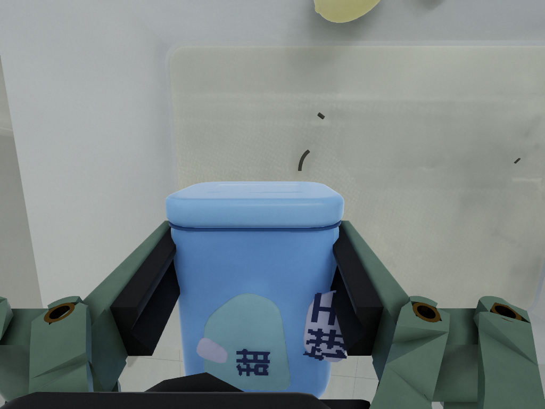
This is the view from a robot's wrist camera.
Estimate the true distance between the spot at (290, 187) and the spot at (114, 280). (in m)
0.078
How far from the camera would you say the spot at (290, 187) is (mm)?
118
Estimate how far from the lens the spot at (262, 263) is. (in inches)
3.7
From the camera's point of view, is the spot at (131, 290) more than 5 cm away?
yes
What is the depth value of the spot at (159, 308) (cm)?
8.7
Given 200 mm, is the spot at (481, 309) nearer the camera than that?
yes
